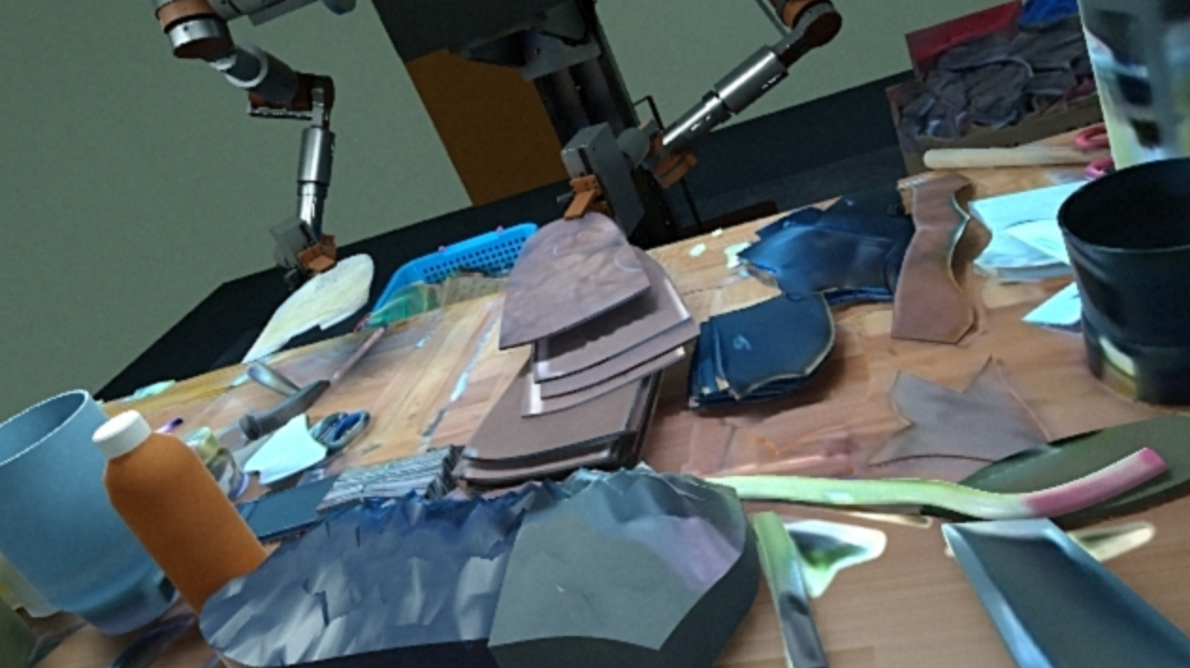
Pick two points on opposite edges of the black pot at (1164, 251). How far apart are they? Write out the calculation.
Real span ≈ 18.5 cm
Opposite edges: (1164, 160), (1188, 406)
Span in pixels = √((1188 - 1164)² + (406 - 160)²) = 247 px
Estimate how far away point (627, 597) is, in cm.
59.8
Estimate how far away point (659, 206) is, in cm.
162.6
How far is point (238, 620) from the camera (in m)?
0.732
